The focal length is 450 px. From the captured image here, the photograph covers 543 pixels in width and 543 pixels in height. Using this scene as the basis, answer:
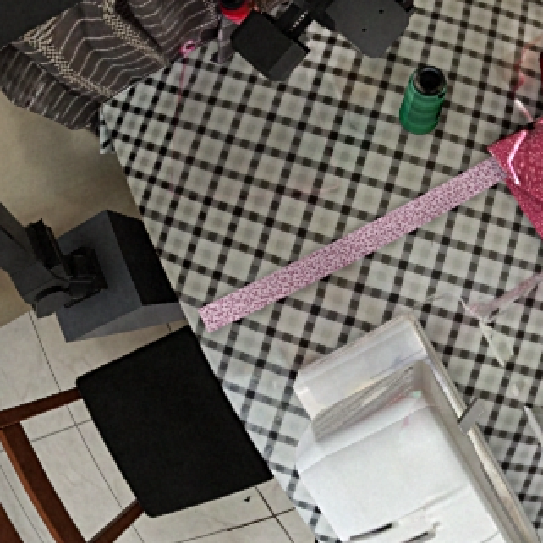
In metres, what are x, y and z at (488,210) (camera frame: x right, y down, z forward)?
(0.257, -0.066, 0.483)

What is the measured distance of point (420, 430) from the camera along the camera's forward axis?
0.24 meters

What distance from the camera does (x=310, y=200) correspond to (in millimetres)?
524

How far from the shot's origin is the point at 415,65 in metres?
0.50

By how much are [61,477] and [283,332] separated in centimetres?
141.1

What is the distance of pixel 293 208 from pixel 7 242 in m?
0.32

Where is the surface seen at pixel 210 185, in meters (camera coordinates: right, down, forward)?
(-0.077, -0.106, 0.548)

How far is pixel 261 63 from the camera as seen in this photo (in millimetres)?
343

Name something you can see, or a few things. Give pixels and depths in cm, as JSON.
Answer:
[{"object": "chair", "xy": [185, 462], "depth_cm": 89.9}, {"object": "pink patterned fabric strip", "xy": [296, 274], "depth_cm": 52.2}, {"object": "white sewing machine", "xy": [381, 482], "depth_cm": 23.9}, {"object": "green cylinder", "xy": [428, 80], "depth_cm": 41.3}]

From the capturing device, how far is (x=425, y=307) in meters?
0.50

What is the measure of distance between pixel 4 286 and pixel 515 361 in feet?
4.06

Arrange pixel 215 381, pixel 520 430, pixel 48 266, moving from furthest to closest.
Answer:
pixel 215 381 > pixel 520 430 > pixel 48 266

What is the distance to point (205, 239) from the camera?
0.55m

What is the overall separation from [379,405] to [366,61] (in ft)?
1.41

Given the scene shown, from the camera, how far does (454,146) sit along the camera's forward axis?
19.34 inches

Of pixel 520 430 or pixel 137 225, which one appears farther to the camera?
pixel 137 225

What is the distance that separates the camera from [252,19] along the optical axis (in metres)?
0.33

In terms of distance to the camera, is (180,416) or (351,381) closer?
(351,381)
